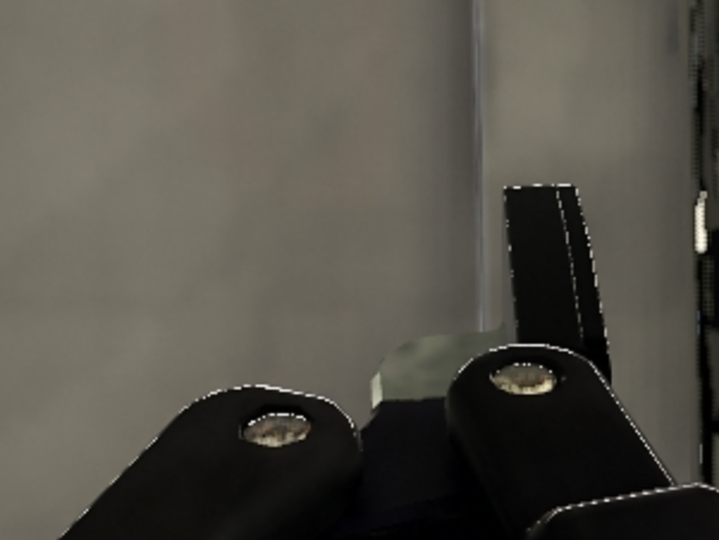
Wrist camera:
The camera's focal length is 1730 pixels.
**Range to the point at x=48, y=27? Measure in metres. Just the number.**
0.216

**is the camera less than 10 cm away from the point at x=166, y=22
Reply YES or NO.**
NO

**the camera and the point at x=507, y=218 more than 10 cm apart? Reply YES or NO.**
YES

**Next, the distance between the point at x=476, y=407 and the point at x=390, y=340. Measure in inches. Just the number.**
3.6

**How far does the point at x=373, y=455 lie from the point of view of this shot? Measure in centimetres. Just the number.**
12.8

